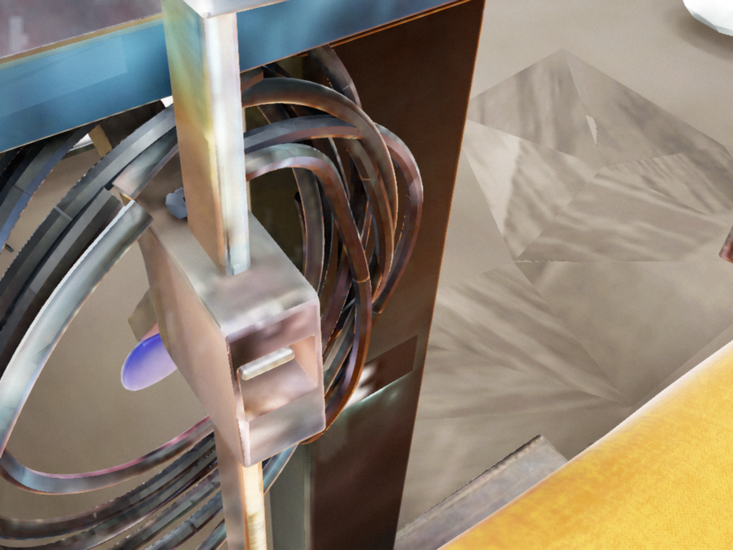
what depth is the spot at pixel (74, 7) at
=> 139 mm
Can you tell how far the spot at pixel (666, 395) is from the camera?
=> 534 mm
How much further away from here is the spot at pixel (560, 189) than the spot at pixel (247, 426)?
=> 1116 mm
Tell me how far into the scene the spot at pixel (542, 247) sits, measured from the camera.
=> 1190 mm
